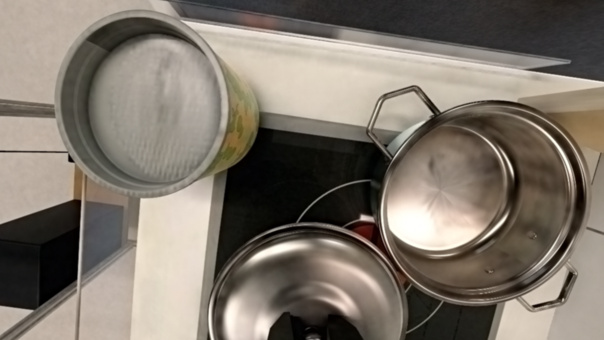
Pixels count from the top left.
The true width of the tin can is 6.8 cm.
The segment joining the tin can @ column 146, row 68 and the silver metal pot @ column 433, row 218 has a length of 17.1 cm.
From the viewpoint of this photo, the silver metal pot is 13.8 cm away.
